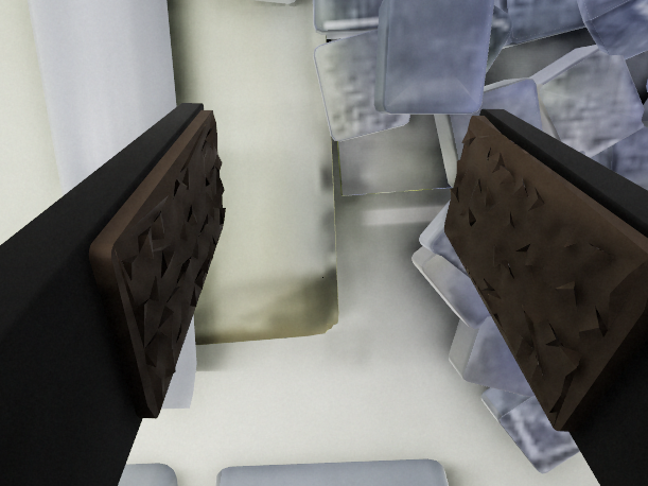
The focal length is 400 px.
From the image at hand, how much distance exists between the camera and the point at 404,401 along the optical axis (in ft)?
0.562

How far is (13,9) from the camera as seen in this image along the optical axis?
4.46 inches

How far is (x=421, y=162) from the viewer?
0.147 metres

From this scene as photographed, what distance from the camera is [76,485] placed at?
0.109ft

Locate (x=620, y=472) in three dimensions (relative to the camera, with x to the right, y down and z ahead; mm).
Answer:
(29, 23, 43)

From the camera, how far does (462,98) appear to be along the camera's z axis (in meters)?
0.110

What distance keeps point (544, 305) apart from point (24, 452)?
5.4cm

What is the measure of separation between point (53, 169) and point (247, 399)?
11.5 cm

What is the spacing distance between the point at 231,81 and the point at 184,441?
0.485 ft

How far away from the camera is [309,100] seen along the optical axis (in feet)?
0.413

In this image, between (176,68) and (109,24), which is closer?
(109,24)

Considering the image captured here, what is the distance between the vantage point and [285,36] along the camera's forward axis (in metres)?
0.120

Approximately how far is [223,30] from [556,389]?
0.401ft

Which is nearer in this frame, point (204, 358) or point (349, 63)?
point (349, 63)

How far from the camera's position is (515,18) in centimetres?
11.7

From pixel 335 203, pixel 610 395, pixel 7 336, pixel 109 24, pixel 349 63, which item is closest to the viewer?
pixel 7 336

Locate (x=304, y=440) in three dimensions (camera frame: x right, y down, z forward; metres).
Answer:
(-0.009, 0.083, 0.173)

